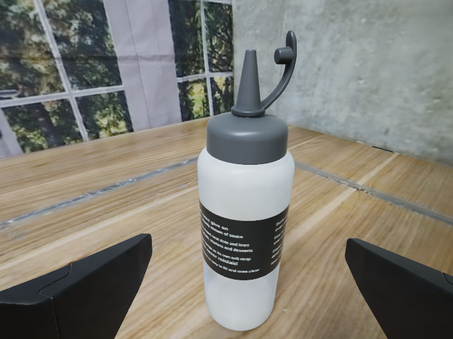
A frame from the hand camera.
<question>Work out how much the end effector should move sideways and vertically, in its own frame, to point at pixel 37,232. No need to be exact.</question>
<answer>Left 10 inches, down 3 inches</answer>
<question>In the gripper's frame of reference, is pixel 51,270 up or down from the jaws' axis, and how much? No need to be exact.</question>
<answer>Down 4 inches</answer>
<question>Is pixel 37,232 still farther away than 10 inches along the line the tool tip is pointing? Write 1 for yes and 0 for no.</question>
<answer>0</answer>
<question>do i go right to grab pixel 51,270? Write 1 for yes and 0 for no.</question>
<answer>0</answer>
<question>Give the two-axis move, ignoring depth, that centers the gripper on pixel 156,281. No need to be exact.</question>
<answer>Left 3 inches, down 4 inches</answer>
